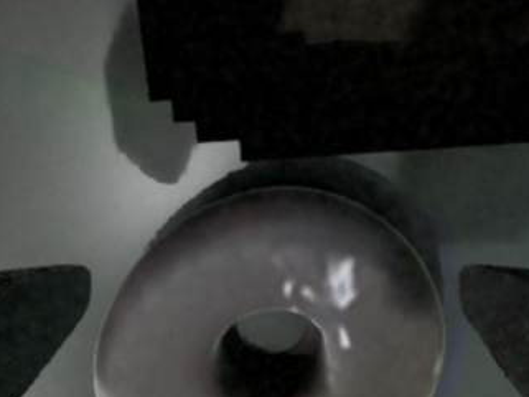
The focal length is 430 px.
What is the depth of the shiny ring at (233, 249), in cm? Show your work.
Actual size ~ 11.2 cm
Edge pixels: (97, 340), (444, 340)
Size in the image = 444 - 97 = 347 px
Distance = focal length * actual size / size in the image = 430 * 11.2 / 347 = 13.9 cm
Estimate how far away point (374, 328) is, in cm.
13.7
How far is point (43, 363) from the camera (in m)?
0.09
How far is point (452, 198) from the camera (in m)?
0.16
